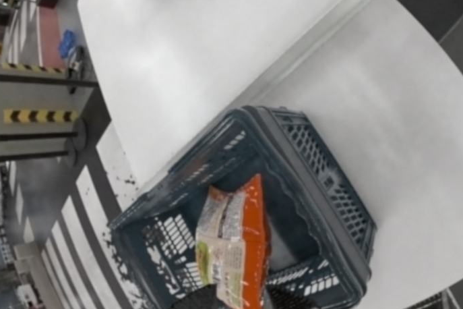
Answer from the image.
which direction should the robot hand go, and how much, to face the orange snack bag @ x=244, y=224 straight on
right 0.3 in, up 1.3 in

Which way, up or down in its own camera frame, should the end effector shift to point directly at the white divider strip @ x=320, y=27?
up

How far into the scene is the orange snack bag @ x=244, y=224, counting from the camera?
9.7 in

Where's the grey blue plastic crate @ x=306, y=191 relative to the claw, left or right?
right

